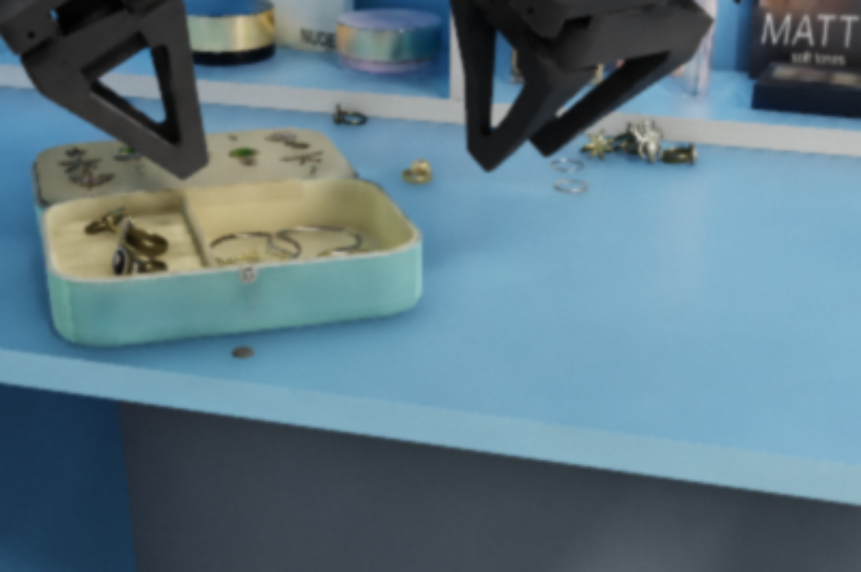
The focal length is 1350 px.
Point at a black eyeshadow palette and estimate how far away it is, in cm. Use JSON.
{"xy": [793, 95], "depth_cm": 82.7}
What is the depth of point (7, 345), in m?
0.565
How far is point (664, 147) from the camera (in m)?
0.825
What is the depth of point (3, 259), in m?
0.653
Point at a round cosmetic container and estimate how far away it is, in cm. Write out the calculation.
Pixel: (403, 41)
Edge pixels: (337, 34), (443, 34)
Size in the image = 443 − 337 = 106 px
Real size ≈ 7.1 cm
Depth = focal length × real size / size in the image = 1350 × 7.1 / 106 = 90.4 cm
